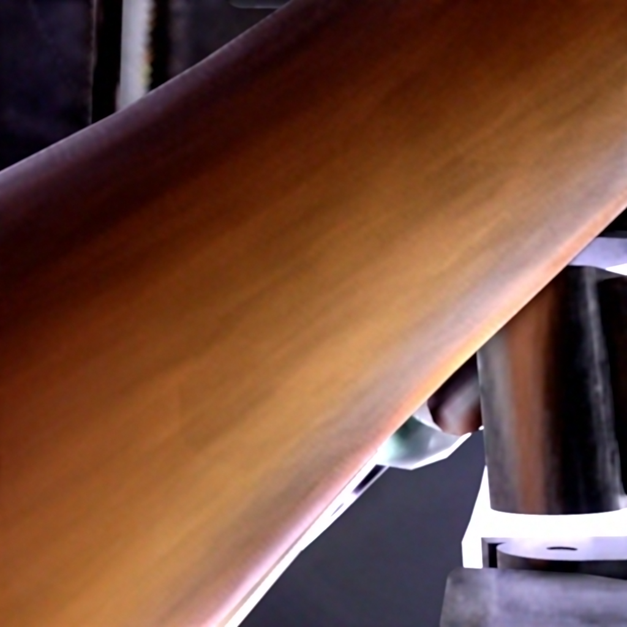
Input: The point at x=250, y=615 and the point at x=59, y=112: which one is nearer to the camera? Answer in a sentence.
Output: Checking the point at x=250, y=615 against the point at x=59, y=112, the one with less depth is the point at x=59, y=112.
Input: farther from camera: the point at x=296, y=443 or the point at x=522, y=496? Answer in a sentence.
Output: From the camera's viewpoint, the farther of the point at x=296, y=443 and the point at x=522, y=496 is the point at x=522, y=496.
Input: How far does the point at x=166, y=614 lie from the point of view of this shot? Round it. Answer in a sentence.
Output: The distance between the camera and the point at x=166, y=614 comes out to 0.04 metres.
Input: For my depth test, please say which of the point at x=187, y=375 and the point at x=398, y=476 is the farther object. Answer in a sentence.
Output: Looking at the point at x=187, y=375 and the point at x=398, y=476, the one further back is the point at x=398, y=476.
Input: Any idea how far the point at x=250, y=615 is from the point at x=59, y=112? Round it. Answer in a sentence.
Output: As the crow flies, the point at x=250, y=615 to the point at x=59, y=112 is 0.13 metres.
Input: distance between the point at x=522, y=496 and the point at x=398, y=476? Round it. Answer in a sentence.
Output: The distance from the point at x=522, y=496 to the point at x=398, y=476 is 0.13 metres.
